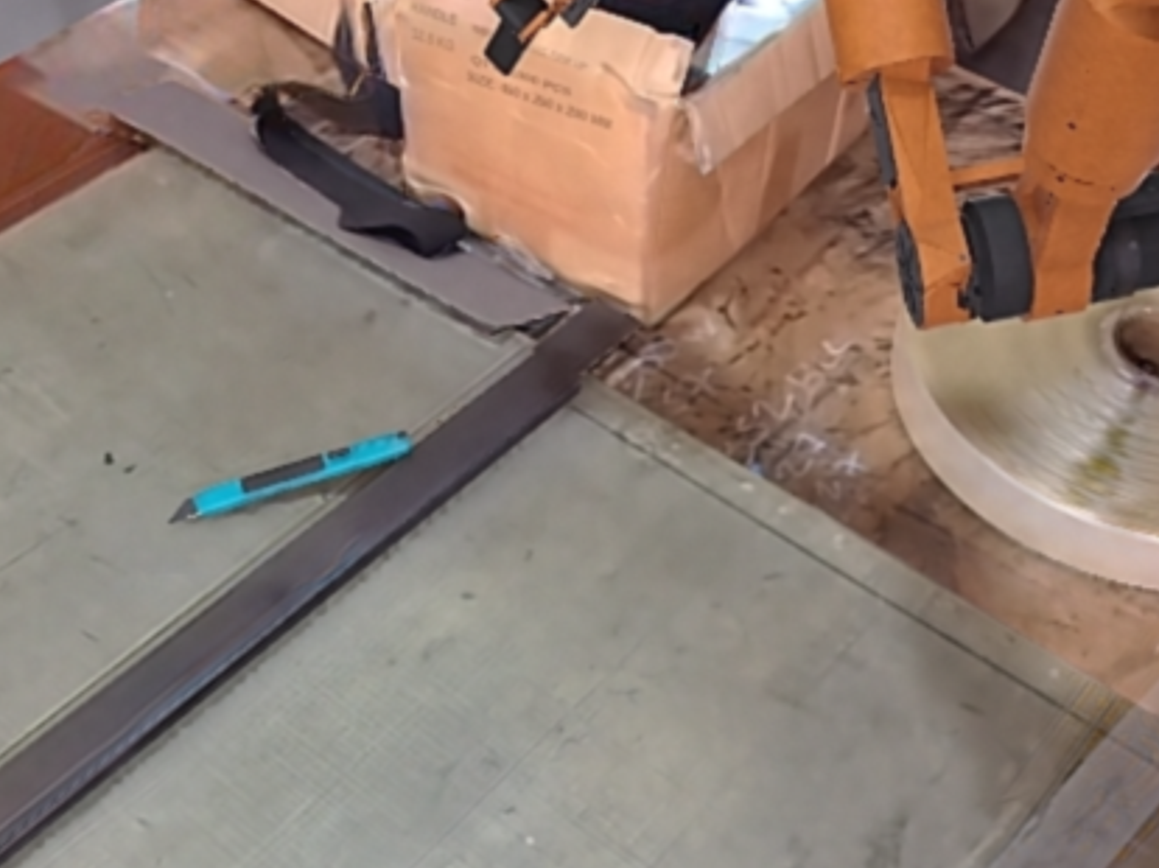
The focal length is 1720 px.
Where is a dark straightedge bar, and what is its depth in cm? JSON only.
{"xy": [200, 659], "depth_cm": 105.9}
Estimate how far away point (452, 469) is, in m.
1.18
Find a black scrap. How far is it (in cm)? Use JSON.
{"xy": [362, 208], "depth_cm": 138.8}
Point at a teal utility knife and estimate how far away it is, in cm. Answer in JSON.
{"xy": [233, 491], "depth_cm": 116.3}
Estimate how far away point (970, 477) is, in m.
1.23
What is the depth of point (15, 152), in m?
1.43
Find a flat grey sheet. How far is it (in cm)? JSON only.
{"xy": [228, 152], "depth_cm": 141.9}
